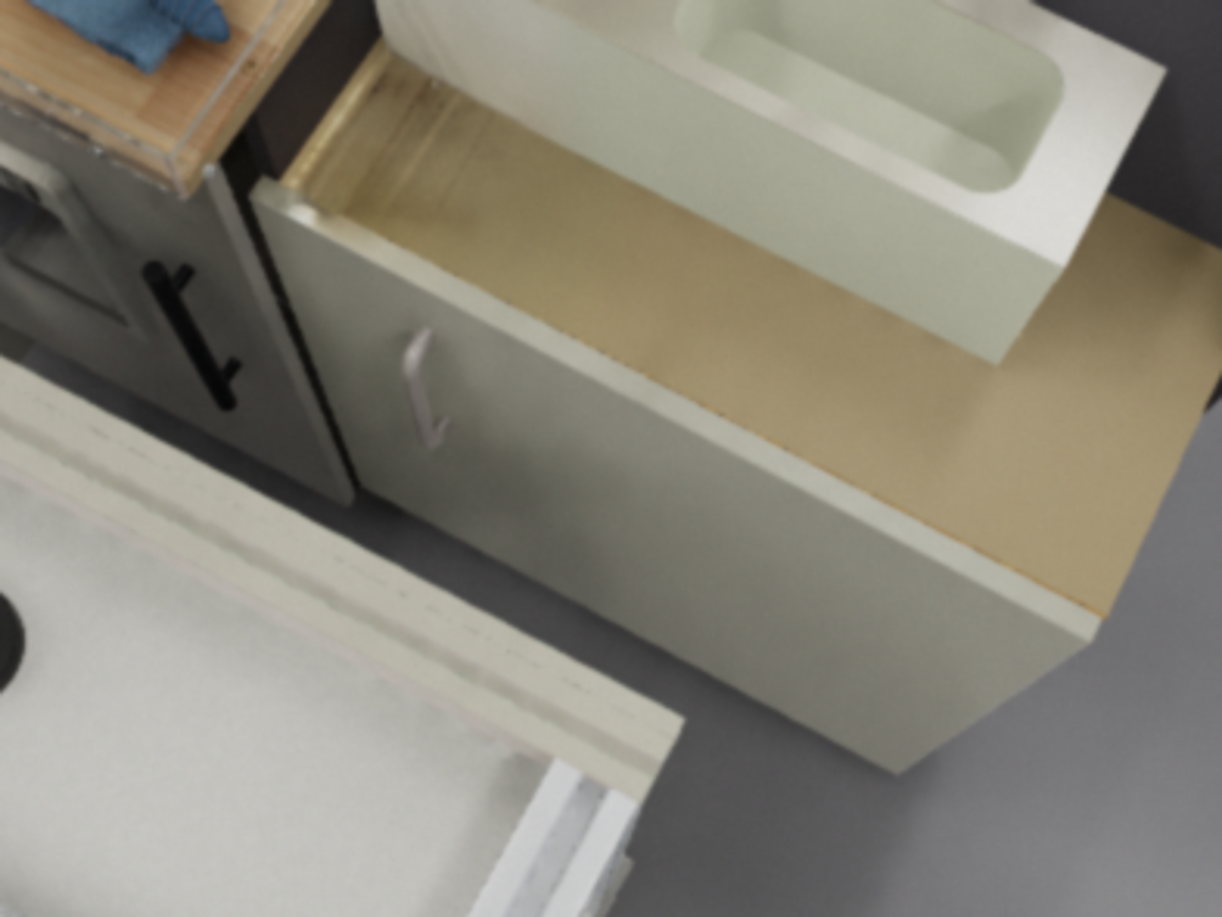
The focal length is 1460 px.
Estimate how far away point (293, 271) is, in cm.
76.4
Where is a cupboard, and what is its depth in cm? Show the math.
Pixel: (778, 576)
Endpoints: (298, 325), (1005, 699)
Apparent size = sqrt((1005 - 298)**2 + (699 - 325)**2) = 800 px
Actual size ~ 45.0 cm
Distance from the camera = focal length * actual size / apparent size = 1460 * 45.0 / 800 = 82.1 cm
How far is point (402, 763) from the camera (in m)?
0.61
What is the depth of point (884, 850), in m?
1.08
